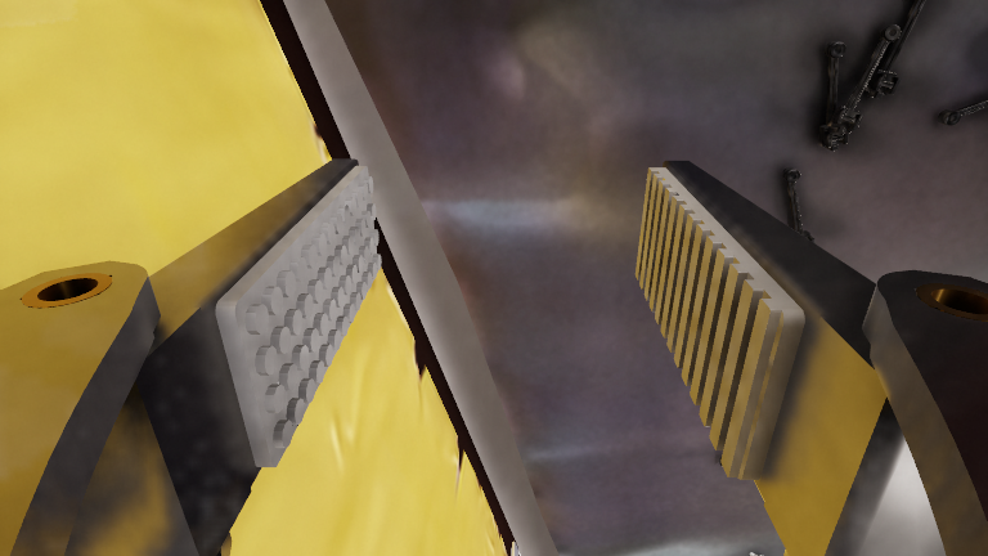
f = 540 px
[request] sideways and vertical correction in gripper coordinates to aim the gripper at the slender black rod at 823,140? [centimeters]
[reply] Right: 15 cm, down: 2 cm.
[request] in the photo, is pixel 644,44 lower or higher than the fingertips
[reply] Higher.
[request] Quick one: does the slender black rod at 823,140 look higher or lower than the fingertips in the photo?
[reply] Higher.
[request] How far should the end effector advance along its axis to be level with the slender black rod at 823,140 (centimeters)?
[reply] 18 cm.
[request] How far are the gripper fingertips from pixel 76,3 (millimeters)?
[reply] 149 mm.
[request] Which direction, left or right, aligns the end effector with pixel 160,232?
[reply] Left.
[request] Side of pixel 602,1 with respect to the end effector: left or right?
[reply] Right.
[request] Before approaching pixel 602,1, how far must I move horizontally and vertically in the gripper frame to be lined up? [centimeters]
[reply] Right: 4 cm, up: 4 cm.
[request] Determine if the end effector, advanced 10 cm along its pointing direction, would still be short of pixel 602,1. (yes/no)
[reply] Yes.
